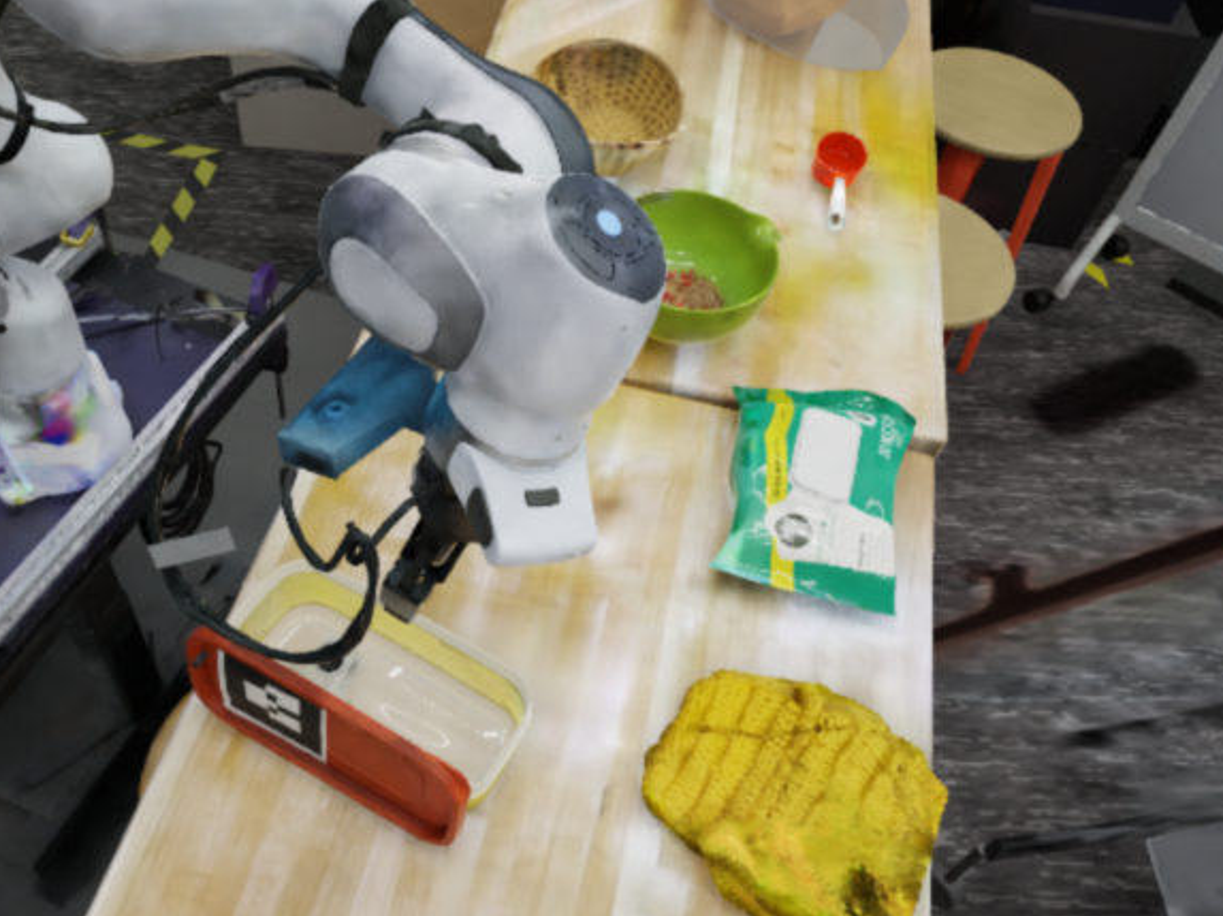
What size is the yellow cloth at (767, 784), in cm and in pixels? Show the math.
Physical size ≈ 21.6 cm
Edge pixels: (673, 721), (921, 887)
Size in pixels = √((921 - 673)² + (887 - 721)²) = 298 px
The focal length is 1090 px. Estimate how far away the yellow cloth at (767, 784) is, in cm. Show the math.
Distance = focal length × physical size / size in pixels = 1090 × 21.6 / 298 = 79.0 cm
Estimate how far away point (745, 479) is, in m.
0.992
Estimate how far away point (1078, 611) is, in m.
2.167
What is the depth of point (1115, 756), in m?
1.985
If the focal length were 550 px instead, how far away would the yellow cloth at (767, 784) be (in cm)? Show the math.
Distance = focal length × physical size / size in pixels = 550 × 21.6 / 298 = 39.9 cm
